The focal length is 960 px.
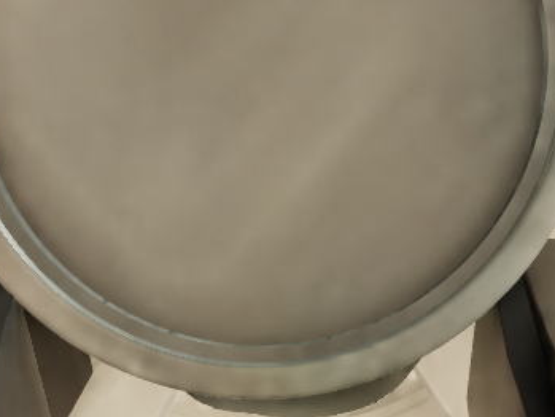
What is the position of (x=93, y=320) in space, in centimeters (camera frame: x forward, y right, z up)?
(9.2, -1.7, -1.1)

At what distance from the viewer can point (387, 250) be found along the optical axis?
0.308 ft

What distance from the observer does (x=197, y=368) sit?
0.091 m

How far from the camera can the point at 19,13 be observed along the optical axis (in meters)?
0.096

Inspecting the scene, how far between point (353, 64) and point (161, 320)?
0.031m

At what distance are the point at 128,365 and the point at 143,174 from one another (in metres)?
0.019

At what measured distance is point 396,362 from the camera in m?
0.090

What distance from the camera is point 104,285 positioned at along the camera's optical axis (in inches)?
3.74

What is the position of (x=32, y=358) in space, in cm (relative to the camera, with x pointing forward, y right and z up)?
(9.8, -2.5, -1.5)

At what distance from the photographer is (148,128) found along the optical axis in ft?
0.312

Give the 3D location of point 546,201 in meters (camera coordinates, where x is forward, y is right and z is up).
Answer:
(0.090, 0.026, 0.001)

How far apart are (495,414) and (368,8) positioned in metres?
0.041

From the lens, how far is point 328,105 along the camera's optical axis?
94 millimetres

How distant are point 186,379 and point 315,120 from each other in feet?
0.092

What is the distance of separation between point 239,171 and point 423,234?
0.76 inches

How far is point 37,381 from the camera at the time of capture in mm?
99

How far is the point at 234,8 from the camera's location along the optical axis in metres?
0.095
